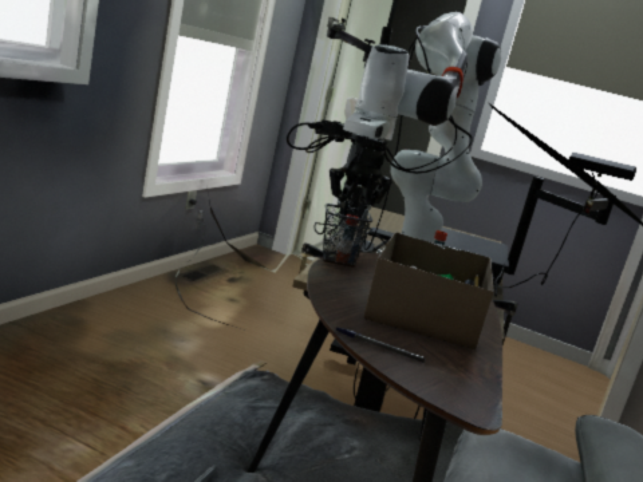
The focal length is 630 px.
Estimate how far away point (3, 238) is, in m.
2.462
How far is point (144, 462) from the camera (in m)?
1.331
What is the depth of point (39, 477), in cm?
183.5
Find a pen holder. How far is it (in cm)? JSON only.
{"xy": [327, 257], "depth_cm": 132.1}
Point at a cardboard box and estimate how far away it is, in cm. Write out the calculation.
Pixel: (434, 300)
Edges: (373, 273), (488, 305)
Apparent size = sqrt((488 - 373)^2 + (305 - 273)^2) = 119 px
Real size ≈ 19.8 cm
Depth = focal length * real size / apparent size = 630 * 19.8 / 119 = 104.8 cm
